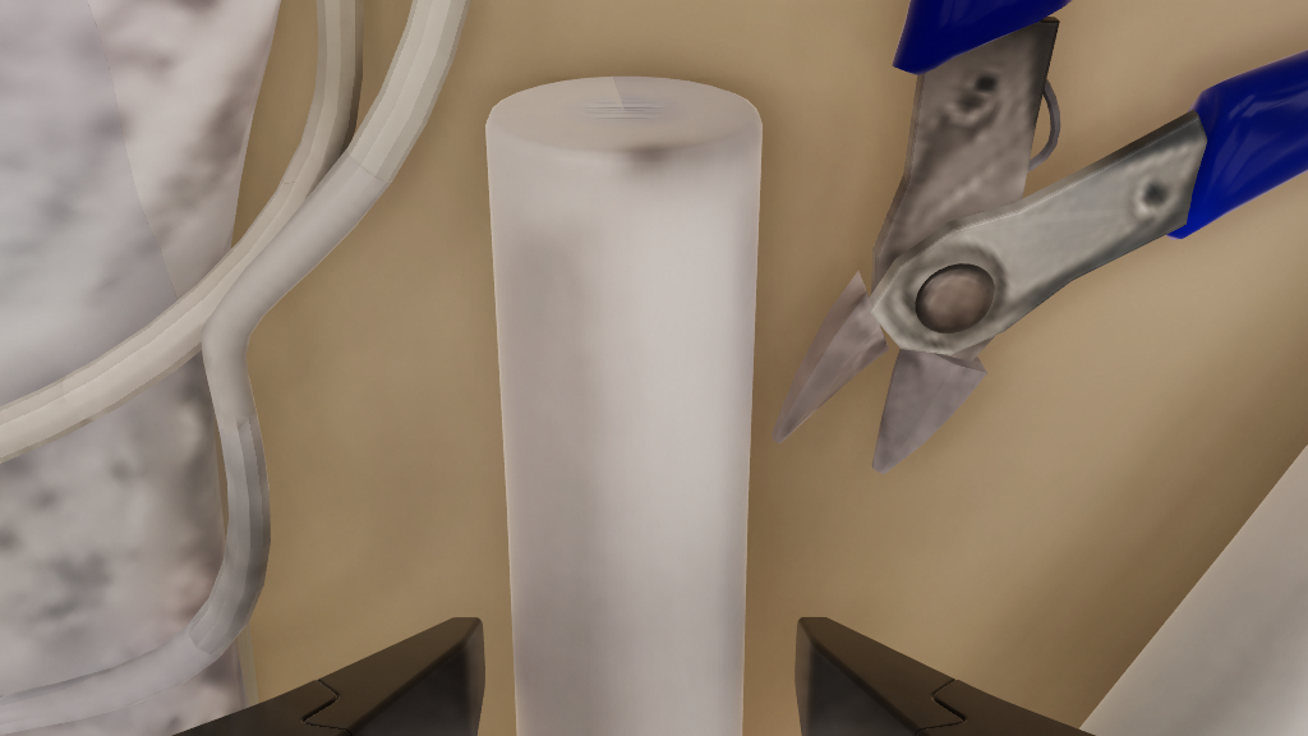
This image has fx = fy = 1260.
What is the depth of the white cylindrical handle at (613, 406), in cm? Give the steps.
Physical size ≈ 2.9 cm
Edge pixels: (500, 406), (752, 406)
Size in the image = 752 - 500 = 252 px
Distance from the camera = focal length · physical size / size in the image = 1260 · 2.9 / 252 = 14.5 cm
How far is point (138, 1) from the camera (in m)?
0.133
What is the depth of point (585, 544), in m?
0.144
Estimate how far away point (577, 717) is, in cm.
15.6
